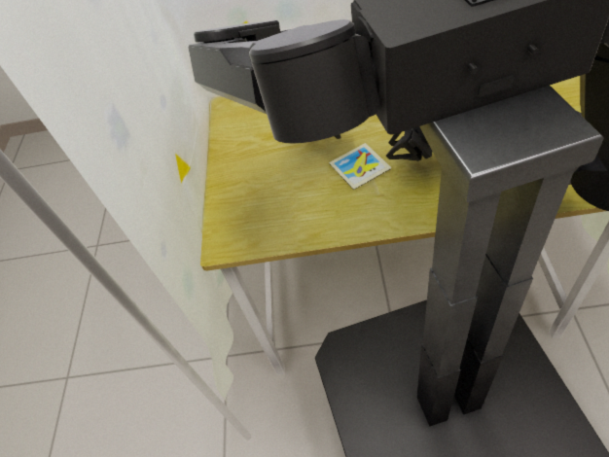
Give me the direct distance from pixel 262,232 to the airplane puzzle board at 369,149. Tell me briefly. The distance is about 34.7 centimeters.
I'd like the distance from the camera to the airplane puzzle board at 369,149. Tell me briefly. Its depth is about 122.9 centimeters.
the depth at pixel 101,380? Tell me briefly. Maybe 177.8 centimeters.
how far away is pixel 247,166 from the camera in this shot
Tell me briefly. The camera is 126.4 centimeters from pixel 247,166.
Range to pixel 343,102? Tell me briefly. Depth: 52.8 centimeters.
